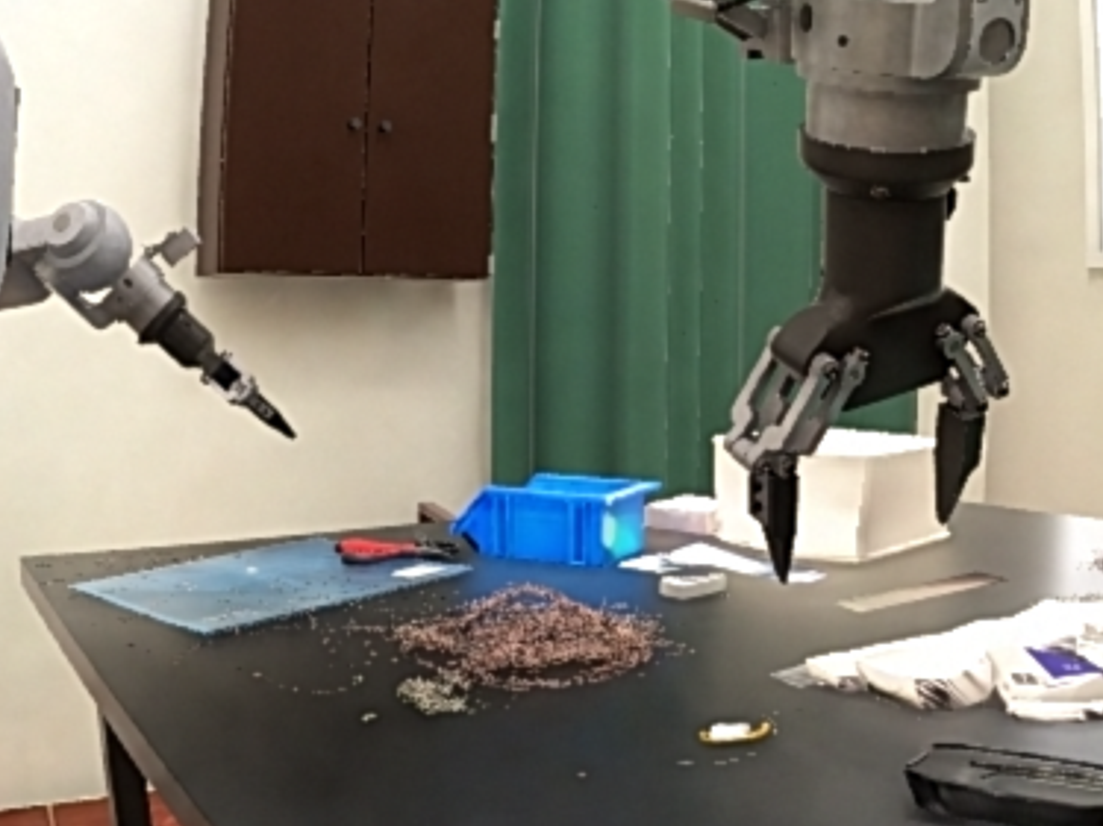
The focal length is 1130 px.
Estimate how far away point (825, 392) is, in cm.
43.8
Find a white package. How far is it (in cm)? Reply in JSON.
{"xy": [1077, 686], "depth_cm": 66.9}
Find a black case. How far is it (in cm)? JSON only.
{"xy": [995, 798], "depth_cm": 51.0}
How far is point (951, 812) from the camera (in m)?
0.528
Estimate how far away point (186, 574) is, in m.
1.017
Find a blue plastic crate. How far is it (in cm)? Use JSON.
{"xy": [495, 515], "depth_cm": 117.7}
